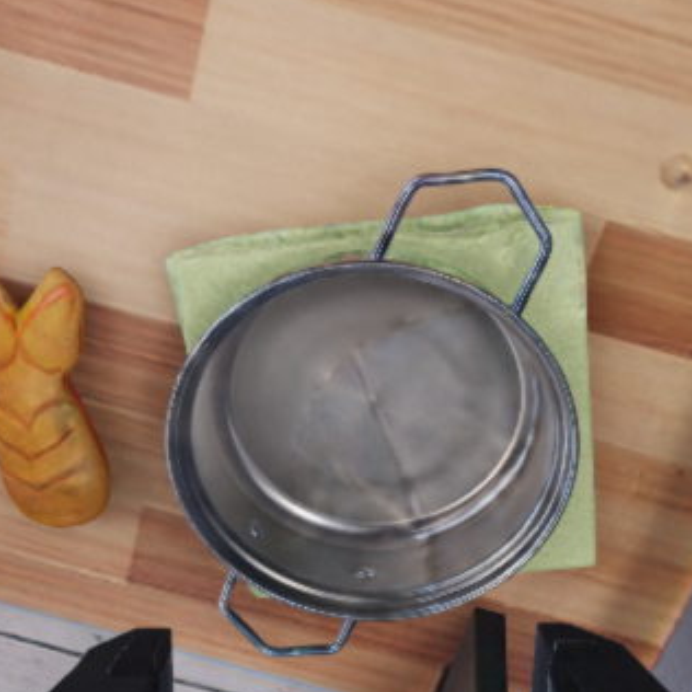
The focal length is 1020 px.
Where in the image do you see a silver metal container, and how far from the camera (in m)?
(401, 491), 0.289 m

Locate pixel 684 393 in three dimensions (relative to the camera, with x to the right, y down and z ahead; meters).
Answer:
(0.092, 0.013, 0.279)

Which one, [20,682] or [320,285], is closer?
[320,285]

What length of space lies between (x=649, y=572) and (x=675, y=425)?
0.161ft

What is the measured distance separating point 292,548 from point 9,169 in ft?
0.416

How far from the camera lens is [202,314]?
0.876 ft

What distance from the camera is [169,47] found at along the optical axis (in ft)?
0.826

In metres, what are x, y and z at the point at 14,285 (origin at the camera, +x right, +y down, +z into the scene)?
(-0.091, -0.016, 0.279)

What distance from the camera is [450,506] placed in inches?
11.37

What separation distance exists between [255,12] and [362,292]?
0.073 metres

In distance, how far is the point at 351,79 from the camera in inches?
9.93

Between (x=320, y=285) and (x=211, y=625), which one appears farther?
(x=211, y=625)

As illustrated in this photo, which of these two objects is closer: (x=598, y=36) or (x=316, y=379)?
(x=598, y=36)

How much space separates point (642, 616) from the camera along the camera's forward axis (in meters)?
0.308

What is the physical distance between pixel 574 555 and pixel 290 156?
0.138m

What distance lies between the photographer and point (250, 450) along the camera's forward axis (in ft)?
0.938

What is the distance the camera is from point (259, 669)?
326 mm

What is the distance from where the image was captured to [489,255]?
0.258 metres
